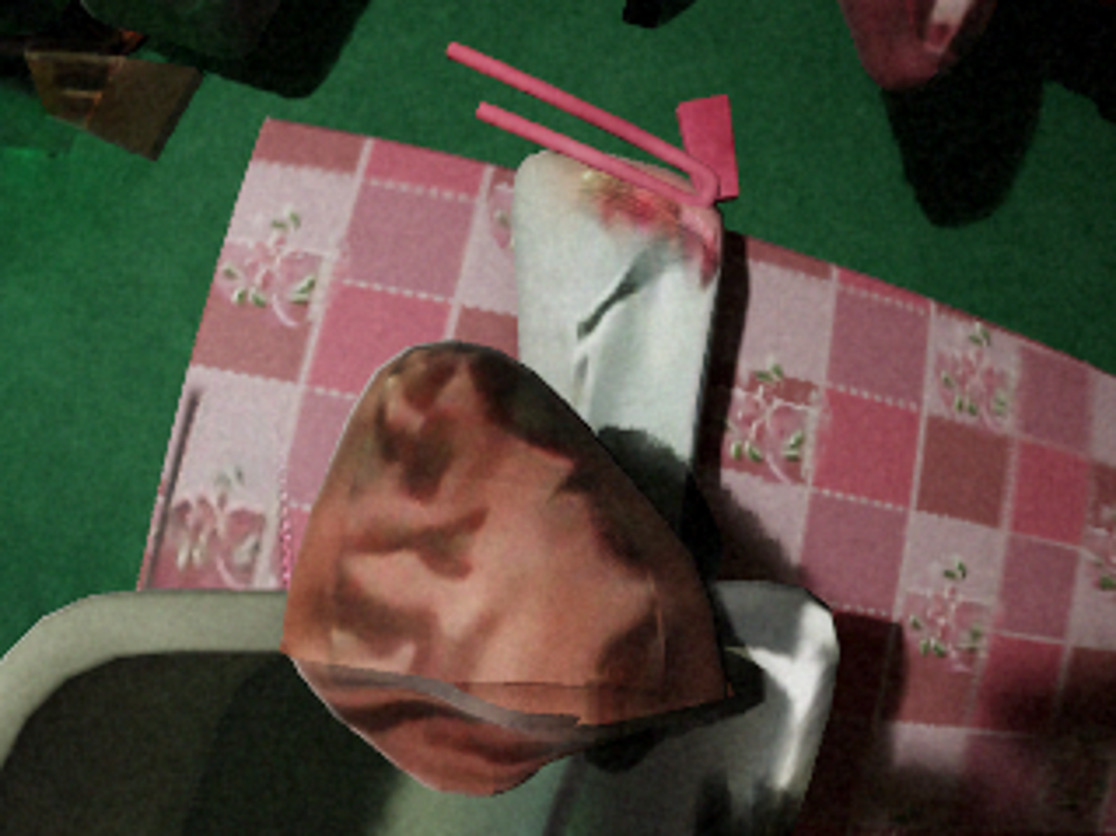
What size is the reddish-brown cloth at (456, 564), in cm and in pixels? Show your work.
True size ~ 12.6 cm
Edges: (343, 432), (607, 741)
Size in the image = sqrt((607 - 343)**2 + (741 - 432)**2) = 406 px
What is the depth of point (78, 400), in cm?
126.2
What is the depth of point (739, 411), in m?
0.55
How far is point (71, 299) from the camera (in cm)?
127.3
